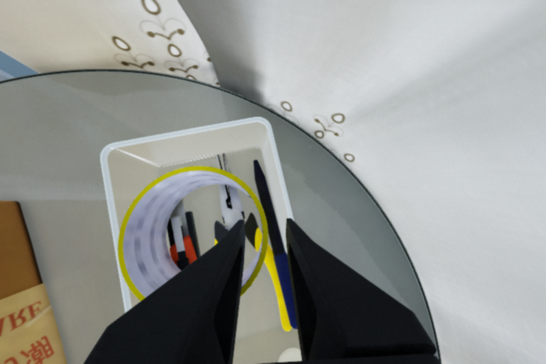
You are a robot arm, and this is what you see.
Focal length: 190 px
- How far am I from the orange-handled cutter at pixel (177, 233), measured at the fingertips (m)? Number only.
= 0.081
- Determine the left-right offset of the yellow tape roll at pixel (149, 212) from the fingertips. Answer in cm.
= 7.7 left
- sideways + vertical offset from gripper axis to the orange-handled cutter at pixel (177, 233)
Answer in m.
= 0.071 left; 0.028 down
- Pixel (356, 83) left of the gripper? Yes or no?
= no
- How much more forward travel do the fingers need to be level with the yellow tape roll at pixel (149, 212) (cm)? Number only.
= 1.3
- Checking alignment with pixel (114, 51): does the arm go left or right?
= left
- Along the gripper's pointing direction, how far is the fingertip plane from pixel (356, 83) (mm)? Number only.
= 26
